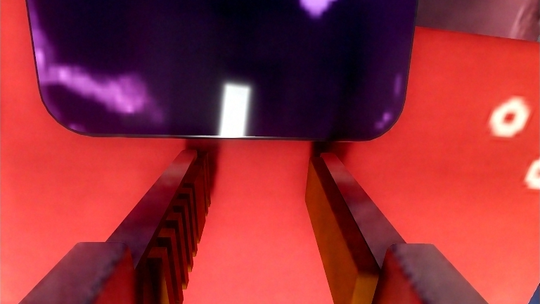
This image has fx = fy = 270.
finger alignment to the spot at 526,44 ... 70 millimeters right; 34 millimeters up.
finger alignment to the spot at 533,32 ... 120 millimeters right; 37 millimeters up.
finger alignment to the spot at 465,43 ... 53 millimeters right; 34 millimeters up.
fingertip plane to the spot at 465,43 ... 6 millimeters.
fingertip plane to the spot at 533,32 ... 58 millimeters.
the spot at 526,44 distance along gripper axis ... 7 millimeters.
